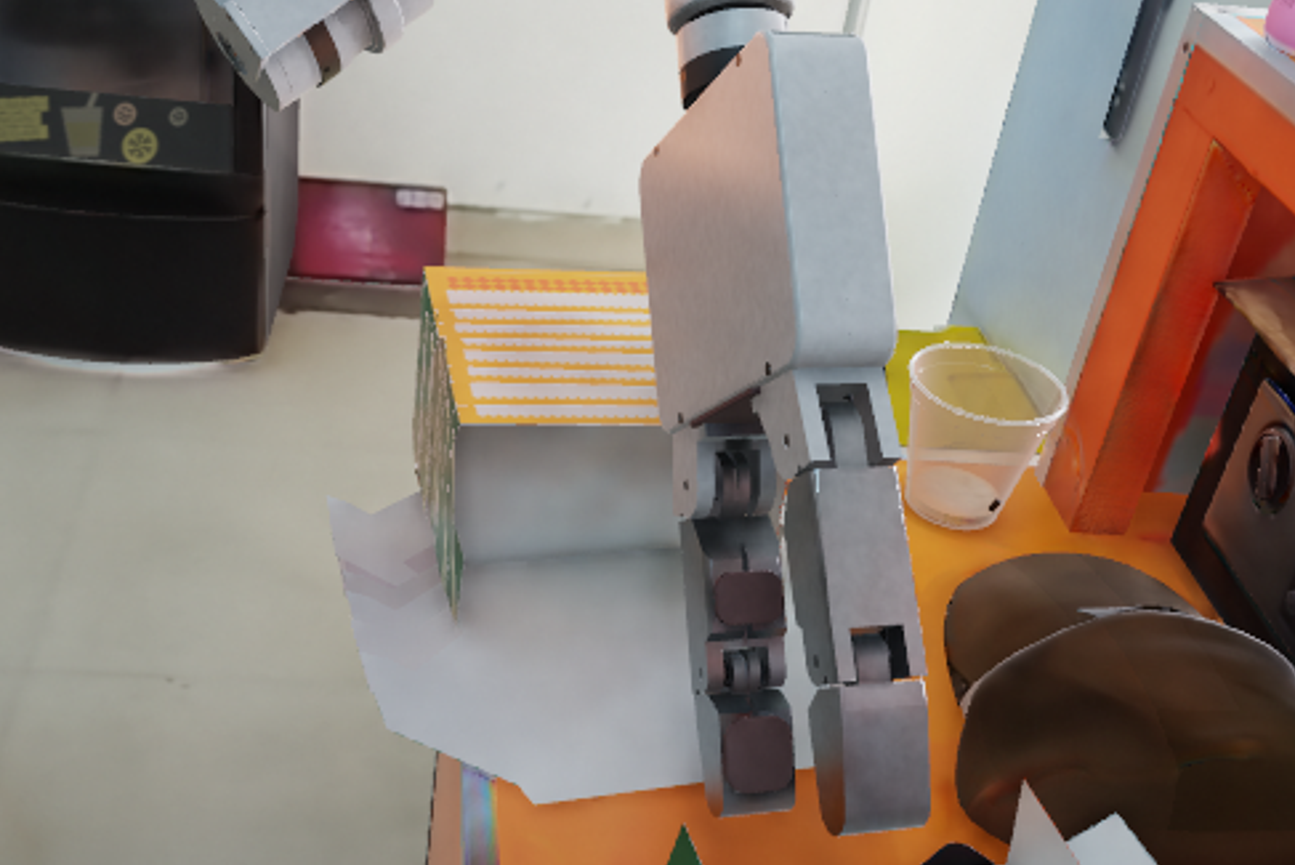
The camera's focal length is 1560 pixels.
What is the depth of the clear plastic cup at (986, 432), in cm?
97.1
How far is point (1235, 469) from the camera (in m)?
0.889
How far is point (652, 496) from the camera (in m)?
0.876
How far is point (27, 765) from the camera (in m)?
1.917
